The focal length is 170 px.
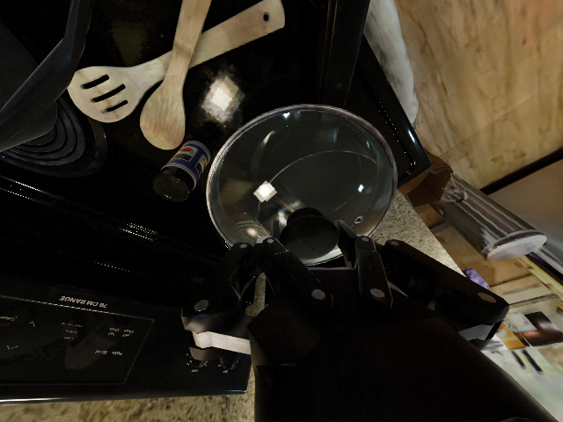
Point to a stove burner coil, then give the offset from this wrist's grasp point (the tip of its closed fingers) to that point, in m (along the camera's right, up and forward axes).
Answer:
[70, 143], offset (-0.359, 0.124, 0.101)

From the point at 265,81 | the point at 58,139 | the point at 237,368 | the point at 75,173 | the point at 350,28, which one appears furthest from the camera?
the point at 237,368

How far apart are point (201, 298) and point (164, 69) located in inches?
11.34

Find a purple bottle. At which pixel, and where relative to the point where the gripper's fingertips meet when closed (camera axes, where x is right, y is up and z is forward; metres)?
[190,155], offset (-0.159, 0.100, 0.082)

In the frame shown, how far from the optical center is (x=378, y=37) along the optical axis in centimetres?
26.6

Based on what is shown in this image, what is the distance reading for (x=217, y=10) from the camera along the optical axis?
0.643 ft

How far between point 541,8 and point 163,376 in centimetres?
202.5

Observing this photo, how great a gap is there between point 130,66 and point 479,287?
39.3cm

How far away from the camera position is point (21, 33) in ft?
0.654

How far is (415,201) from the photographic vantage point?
1139 millimetres

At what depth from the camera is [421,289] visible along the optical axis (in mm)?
104

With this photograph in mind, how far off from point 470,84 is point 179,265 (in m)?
1.752

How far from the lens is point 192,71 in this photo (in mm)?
231

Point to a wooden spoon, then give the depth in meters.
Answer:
[162,133], 0.270 meters

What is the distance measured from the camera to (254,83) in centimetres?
24.2

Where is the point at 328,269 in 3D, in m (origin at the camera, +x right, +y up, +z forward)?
(0.027, -0.034, 0.099)

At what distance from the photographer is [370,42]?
282 mm

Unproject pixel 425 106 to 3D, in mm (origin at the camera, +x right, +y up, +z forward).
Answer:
(912, 661, 1095)

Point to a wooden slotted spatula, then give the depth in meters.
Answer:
(144, 77), 0.225 meters

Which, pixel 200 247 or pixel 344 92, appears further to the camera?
pixel 200 247

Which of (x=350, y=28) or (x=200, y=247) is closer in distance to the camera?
(x=350, y=28)
